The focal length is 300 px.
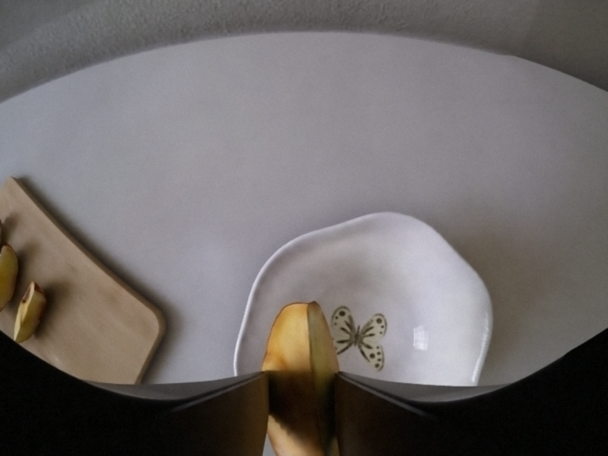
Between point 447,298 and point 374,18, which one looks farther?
point 374,18

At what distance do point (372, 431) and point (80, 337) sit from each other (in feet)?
0.70

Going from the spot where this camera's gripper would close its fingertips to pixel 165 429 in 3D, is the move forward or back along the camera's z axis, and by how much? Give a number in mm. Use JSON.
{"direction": "back", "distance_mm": 65}

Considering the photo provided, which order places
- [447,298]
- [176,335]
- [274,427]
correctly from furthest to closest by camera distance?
[176,335] → [447,298] → [274,427]

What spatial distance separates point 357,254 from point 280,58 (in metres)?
0.16

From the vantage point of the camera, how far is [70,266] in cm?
17.1

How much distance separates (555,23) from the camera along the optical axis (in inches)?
6.11

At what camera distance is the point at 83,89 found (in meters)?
0.20

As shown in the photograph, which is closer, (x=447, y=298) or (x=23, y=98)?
(x=447, y=298)

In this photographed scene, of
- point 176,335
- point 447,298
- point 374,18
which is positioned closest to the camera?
point 447,298

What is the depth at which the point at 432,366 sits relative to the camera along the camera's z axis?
150 mm

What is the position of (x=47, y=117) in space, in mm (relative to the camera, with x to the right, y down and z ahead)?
(-245, -105, 200)

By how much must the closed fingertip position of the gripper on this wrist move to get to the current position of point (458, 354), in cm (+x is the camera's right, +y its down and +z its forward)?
(8.3, 1.7, 4.8)

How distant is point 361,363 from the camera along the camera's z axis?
0.17 meters

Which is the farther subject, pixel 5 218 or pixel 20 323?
pixel 5 218

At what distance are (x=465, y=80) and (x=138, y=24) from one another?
272mm

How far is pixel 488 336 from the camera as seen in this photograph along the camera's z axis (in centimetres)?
12.1

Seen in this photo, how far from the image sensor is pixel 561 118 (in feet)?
0.67

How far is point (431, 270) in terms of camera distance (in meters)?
0.14

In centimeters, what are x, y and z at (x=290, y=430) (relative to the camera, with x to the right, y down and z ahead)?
(-0.4, 6.0, 7.6)

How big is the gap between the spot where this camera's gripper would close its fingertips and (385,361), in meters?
0.10

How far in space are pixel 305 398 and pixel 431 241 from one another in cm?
9.1

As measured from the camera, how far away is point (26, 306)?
148mm

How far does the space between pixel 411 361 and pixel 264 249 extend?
113 mm

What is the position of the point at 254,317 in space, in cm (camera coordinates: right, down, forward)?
(-2.1, 3.9, 12.5)

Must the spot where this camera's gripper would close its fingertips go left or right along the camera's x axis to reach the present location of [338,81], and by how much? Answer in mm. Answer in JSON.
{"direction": "right", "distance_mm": 27}

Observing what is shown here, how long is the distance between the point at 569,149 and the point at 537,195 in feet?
0.25
